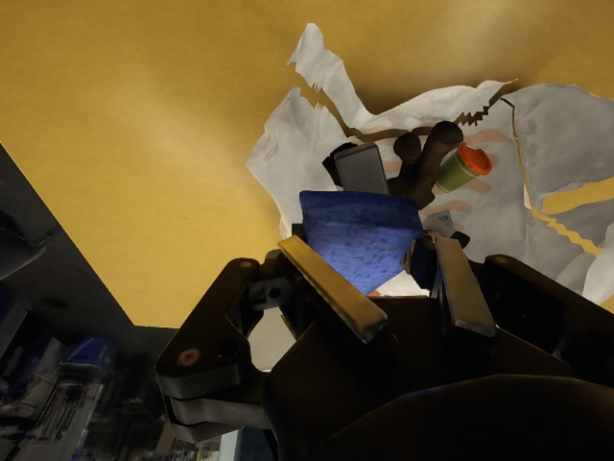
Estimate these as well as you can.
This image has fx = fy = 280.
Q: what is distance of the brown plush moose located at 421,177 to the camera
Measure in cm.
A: 34.8 centimetres
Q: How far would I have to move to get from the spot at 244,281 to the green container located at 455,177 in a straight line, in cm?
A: 33.8 centimetres
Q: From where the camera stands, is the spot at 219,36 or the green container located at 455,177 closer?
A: the spot at 219,36
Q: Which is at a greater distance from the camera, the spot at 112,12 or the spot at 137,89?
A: the spot at 137,89
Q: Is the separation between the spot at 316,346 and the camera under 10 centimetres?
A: yes
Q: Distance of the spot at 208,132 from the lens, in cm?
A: 35.8 centimetres
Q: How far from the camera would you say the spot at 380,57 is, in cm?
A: 29.3 centimetres
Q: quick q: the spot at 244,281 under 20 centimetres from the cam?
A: yes
